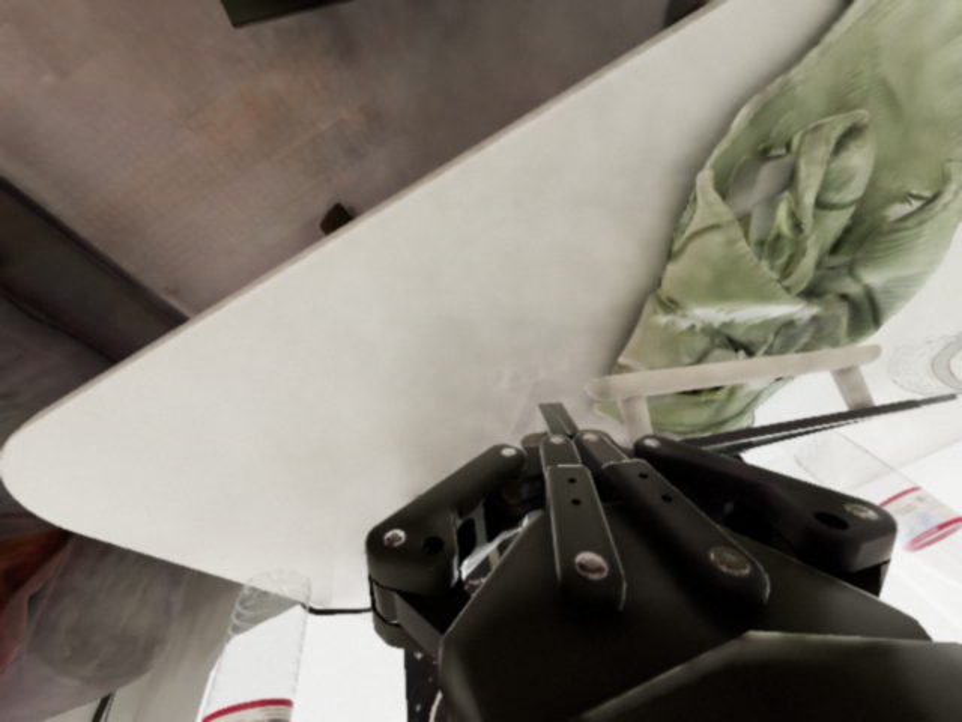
Prompt: I need to know whether the water bottle at x=274, y=609 is less than 20cm from the hand's fingertips. Return a boolean.
Response: False

Prompt: With 5cm more along my pointing direction, would I still be short of the spot at pixel x=224, y=342? Return a boolean.
Response: False

Prompt: Say the move that gets the fingers lined up with the spot at pixel x=647, y=310. Answer in centimeters. Roughly is fine.
Response: Right: 8cm / up: 5cm.

Prompt: From fingertips to the spot at pixel x=353, y=381, what's the distance? Answer in centimeters. Roughly is fine.
Response: 14cm.

